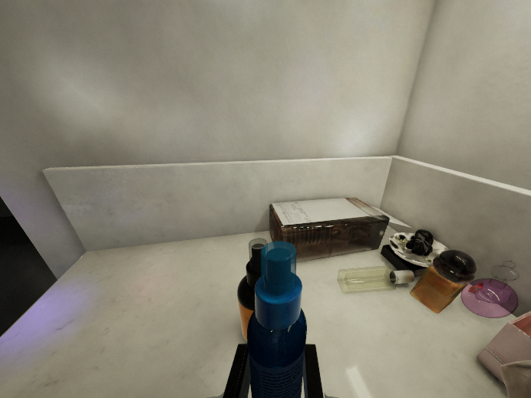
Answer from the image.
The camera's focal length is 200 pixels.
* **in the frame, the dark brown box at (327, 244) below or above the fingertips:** above
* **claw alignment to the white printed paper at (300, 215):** right: 3 cm and up: 3 cm
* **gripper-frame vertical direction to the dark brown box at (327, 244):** down
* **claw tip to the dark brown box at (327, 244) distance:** 25 cm
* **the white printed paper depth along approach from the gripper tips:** 26 cm
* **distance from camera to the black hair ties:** 32 cm
